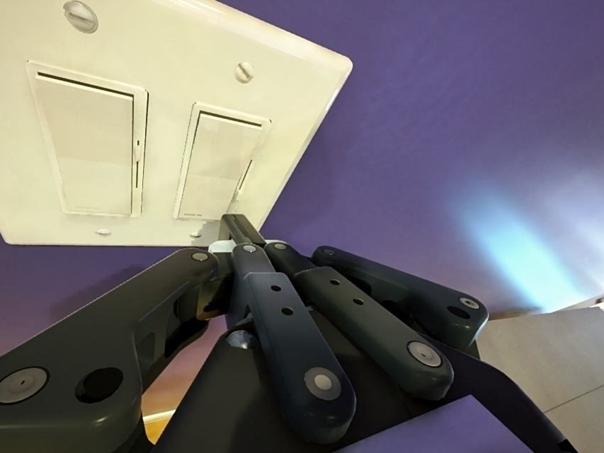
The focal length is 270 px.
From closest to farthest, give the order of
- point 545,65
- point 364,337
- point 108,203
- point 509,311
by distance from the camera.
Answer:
point 364,337
point 108,203
point 545,65
point 509,311

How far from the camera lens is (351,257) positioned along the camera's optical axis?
0.347 ft

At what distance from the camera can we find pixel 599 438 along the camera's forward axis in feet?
2.421

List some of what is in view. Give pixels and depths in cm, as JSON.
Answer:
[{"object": "light switch", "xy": [214, 148], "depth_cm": 10.8}]

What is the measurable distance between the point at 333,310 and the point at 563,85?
181 millimetres

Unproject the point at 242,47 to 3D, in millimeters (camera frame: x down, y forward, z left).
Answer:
(-58, 86, 20)

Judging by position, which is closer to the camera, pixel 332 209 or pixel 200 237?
pixel 200 237

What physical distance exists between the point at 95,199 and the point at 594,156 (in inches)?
13.45

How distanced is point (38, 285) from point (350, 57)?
0.219 m

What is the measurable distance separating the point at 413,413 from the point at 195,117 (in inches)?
4.18

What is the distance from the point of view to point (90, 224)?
0.123 m

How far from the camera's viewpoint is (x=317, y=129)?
129 millimetres

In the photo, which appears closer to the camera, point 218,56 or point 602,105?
point 218,56

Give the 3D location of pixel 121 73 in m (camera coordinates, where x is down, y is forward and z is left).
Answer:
(-0.048, 0.080, 0.057)

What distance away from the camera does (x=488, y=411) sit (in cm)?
5.7

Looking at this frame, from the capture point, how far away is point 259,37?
0.085 meters

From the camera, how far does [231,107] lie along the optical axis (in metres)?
0.101

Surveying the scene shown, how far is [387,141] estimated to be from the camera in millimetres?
149
